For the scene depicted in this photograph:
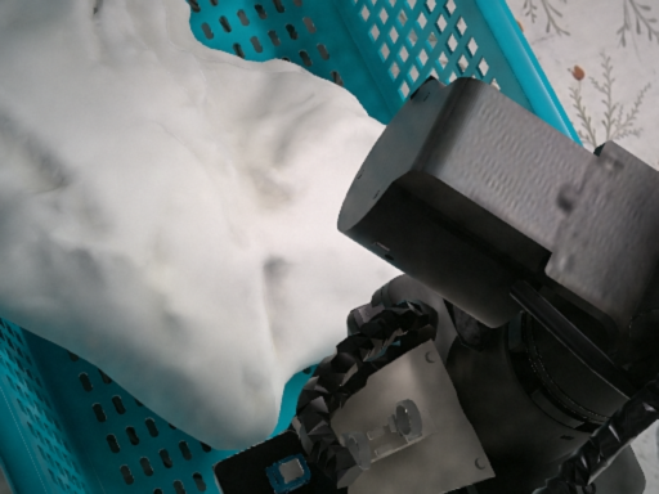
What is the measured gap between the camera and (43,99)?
0.982 metres

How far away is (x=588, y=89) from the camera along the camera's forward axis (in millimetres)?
1114

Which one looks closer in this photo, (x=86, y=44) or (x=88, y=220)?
(x=88, y=220)

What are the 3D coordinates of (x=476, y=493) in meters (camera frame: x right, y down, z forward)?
(0.050, 0.084, 0.827)

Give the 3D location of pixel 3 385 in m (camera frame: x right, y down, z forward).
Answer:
(-0.125, 0.053, 0.926)

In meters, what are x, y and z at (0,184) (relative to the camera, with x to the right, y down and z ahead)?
(-0.130, -0.025, 0.956)

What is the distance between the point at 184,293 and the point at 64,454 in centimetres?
9.0

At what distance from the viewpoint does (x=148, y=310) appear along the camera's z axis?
3.145ft

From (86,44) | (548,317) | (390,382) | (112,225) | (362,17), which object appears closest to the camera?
(548,317)

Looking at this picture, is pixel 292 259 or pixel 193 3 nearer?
pixel 292 259

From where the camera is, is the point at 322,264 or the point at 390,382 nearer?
the point at 390,382

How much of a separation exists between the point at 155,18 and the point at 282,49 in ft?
0.251

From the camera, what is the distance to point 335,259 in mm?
1007

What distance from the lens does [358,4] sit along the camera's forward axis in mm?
1100

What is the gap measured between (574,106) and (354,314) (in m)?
0.283

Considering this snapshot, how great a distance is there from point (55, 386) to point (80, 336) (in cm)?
7.7

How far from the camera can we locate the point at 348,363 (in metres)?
0.780

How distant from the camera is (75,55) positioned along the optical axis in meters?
1.015

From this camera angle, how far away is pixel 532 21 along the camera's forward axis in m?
1.127

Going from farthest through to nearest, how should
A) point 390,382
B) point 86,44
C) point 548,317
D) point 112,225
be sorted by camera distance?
1. point 86,44
2. point 112,225
3. point 390,382
4. point 548,317

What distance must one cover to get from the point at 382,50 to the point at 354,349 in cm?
35.5

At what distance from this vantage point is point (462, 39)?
3.357 feet

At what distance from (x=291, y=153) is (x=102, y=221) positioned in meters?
0.102
